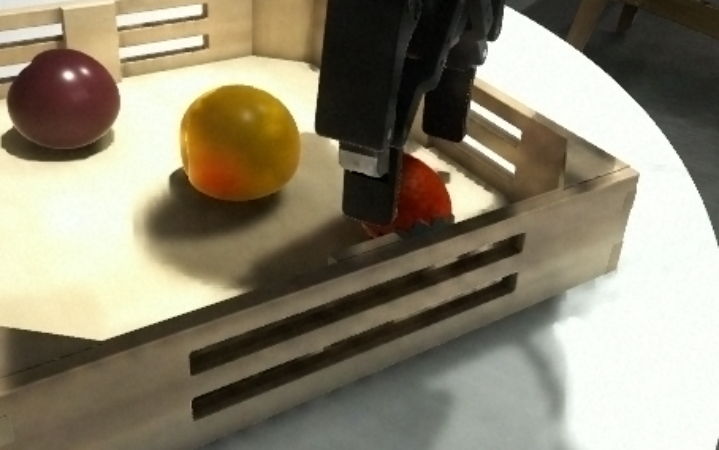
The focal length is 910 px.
the toy plum seen at x=62, y=99 range from camera: 17.9 in
the yellow toy fruit seen at x=238, y=149 range from camera: 16.5 in
pixel x=569, y=354 range from camera: 14.7 in
pixel x=433, y=16 range from camera: 13.3 in
pixel x=51, y=29 range from camera: 24.8 in
pixel x=475, y=377 range from camera: 14.1 in
pixel x=589, y=252 observed depth: 16.0 in
pixel x=75, y=135 distance from lens: 18.2 in
